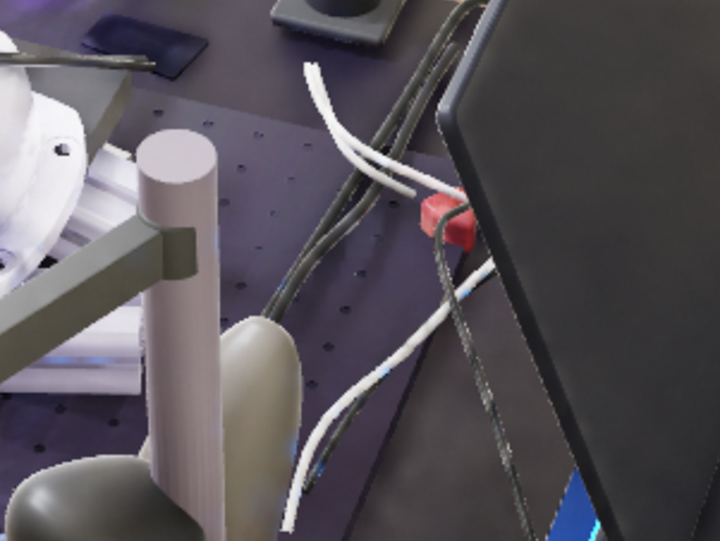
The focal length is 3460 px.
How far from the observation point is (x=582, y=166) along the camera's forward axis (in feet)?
4.136

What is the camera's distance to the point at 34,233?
153.7cm

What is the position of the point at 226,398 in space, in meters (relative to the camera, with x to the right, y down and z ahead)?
(-0.048, 0.046, 1.243)

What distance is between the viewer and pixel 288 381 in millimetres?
1247

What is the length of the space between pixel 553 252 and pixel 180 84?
52.8 cm

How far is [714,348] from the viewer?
1368 millimetres

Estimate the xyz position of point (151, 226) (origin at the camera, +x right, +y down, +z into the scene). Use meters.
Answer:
(-0.067, -0.014, 1.128)

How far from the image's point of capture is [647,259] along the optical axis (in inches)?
51.62

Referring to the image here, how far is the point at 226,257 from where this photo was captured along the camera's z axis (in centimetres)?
162.4

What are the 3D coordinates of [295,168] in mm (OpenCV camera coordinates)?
(-31, -49, 1670)

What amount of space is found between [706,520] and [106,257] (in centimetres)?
33.5

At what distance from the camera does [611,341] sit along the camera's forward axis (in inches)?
50.24

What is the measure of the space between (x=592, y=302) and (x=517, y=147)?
0.264 ft

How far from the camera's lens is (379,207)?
65.04 inches

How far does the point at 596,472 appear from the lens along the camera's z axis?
49.53 inches
